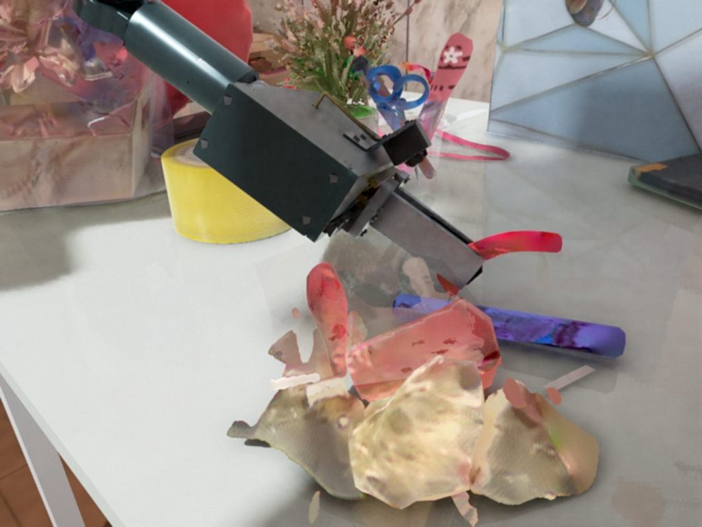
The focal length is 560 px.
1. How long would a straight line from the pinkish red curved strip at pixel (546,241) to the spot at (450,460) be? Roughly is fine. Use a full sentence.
The direct distance between the pinkish red curved strip at pixel (546,241) and the spot at (450,460) works out to 17 cm.
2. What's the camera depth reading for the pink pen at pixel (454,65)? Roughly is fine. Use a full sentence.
From the viewpoint of this photo, the pink pen at pixel (454,65) is 50 cm away.
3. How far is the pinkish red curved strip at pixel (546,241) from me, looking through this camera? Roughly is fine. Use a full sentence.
The z-distance from the camera to the pinkish red curved strip at pixel (546,241) is 34 cm.
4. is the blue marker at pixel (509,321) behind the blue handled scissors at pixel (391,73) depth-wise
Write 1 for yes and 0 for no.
0
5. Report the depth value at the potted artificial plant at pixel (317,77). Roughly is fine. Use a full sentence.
The potted artificial plant at pixel (317,77) has a depth from the camera of 59 cm.
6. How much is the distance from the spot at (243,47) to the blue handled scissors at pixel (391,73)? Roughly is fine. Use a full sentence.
Taking depth into account, the spot at (243,47) and the blue handled scissors at pixel (391,73) are 48 cm apart.
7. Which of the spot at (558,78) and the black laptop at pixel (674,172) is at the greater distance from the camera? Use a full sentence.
Comparing the black laptop at pixel (674,172) and the spot at (558,78), the more distant object is the spot at (558,78).
